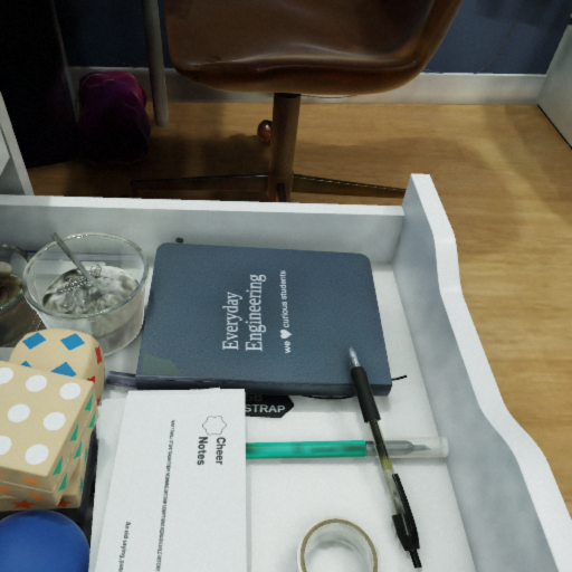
Operator: distance from camera to the thin grey stick at x=70, y=256?
Robot: Maybe 39.5cm.
Operator: Could you estimate how far the magenta bag at x=110, y=96 is from the camera?
Robot: The magenta bag at x=110, y=96 sits about 131.7cm away.
Operator: distance the magenta bag at x=110, y=96 and the thin grey stick at x=70, y=256
Robot: About 105.8cm, straight-line.
Operator: Can you tell me whether the black pen at x=404, y=528 or pixel x=401, y=260 is closer to the camera?
Robot: Closer: the black pen at x=404, y=528
Operator: Say the depth of the brown chair at x=345, y=62.
Robot: It's 79.2cm away.
